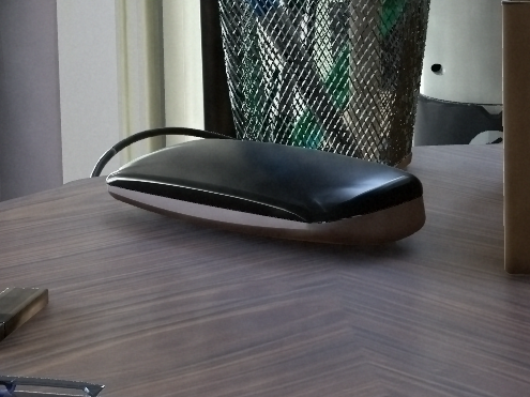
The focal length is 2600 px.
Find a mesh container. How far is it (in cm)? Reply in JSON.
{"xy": [413, 54], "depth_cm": 122.0}
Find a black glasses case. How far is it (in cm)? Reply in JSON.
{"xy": [217, 170], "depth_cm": 109.4}
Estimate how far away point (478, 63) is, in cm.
152.5
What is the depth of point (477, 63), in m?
1.525
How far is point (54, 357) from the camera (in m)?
0.888
